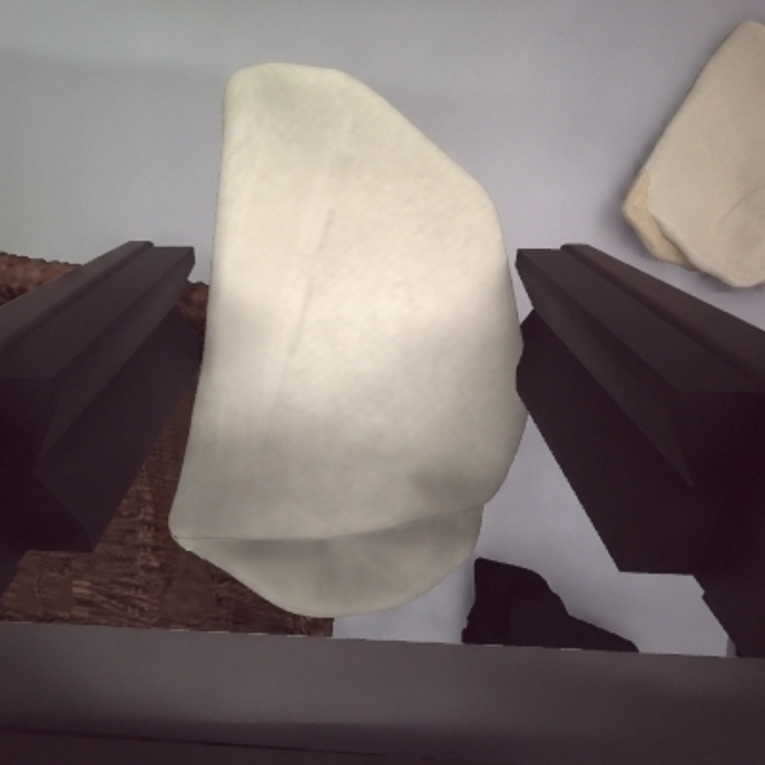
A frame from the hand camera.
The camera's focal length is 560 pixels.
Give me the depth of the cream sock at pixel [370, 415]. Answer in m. The cream sock at pixel [370, 415] sits about 0.096 m away.
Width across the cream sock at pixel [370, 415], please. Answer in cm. roughly 5.4 cm
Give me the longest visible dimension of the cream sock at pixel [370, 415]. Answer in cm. About 9.2 cm, I think.
